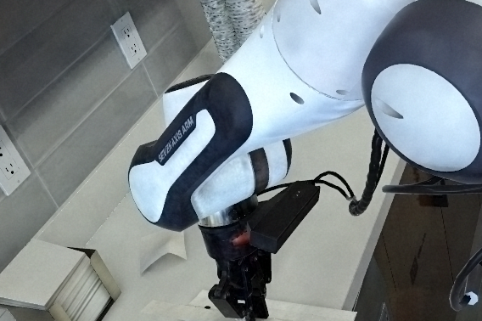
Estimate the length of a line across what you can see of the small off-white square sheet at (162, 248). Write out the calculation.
Physical size ≈ 9.3 cm
Edge pixels: (141, 255), (184, 241)
Size in the image = sqrt((184 - 141)^2 + (255 - 241)^2) = 45 px
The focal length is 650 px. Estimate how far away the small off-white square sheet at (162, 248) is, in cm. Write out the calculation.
Distance = focal length * physical size / size in the image = 650 * 9.3 / 45 = 134.3 cm
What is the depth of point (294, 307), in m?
1.049
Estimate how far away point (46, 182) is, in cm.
126.6
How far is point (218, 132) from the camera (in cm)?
53.5
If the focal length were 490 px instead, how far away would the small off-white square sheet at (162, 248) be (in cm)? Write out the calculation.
Distance = focal length * physical size / size in the image = 490 * 9.3 / 45 = 101.3 cm
